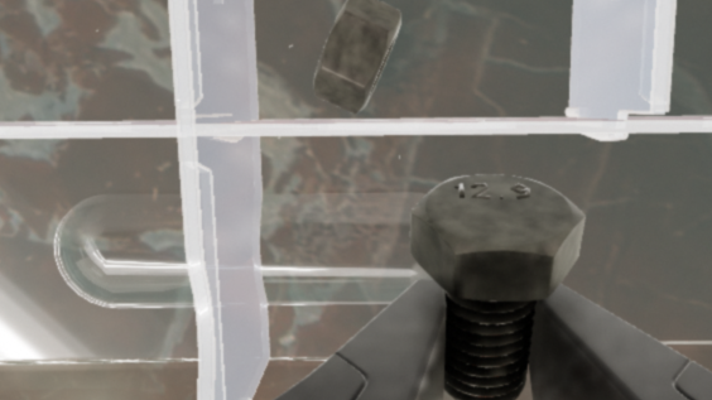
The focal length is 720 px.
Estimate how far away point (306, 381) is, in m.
0.073
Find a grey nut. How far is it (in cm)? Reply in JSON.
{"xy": [366, 37], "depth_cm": 14.1}
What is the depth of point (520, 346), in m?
0.105
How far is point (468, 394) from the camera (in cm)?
10.9
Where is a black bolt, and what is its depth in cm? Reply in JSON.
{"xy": [501, 249], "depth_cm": 9.0}
